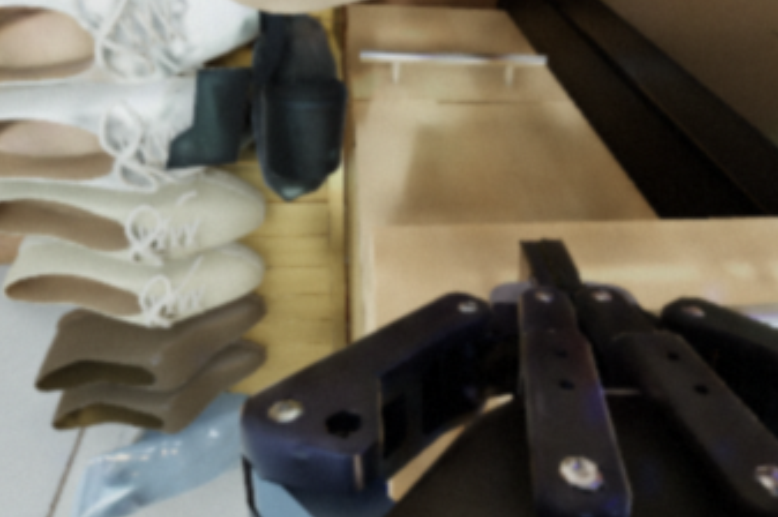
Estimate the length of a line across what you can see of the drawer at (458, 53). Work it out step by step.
Physical size ≈ 23.5 cm
Edge pixels: (348, 55), (537, 53)
Size in the image = √((537 − 348)² + (55 − 53)²) = 189 px
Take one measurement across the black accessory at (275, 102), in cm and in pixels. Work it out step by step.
Physical size ≈ 10.5 cm
Edge pixels: (196, 81), (345, 121)
Size in the image = √((345 − 196)² + (121 − 81)²) = 154 px
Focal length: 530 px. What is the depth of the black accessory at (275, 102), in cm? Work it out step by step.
Distance = focal length × physical size ÷ size in the image = 530 × 10.5 ÷ 154 = 36.1 cm
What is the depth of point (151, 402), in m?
0.57
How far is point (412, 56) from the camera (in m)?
0.54
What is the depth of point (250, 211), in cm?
48.6
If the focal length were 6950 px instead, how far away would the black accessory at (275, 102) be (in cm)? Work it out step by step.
Distance = focal length × physical size ÷ size in the image = 6950 × 10.5 ÷ 154 = 473.9 cm
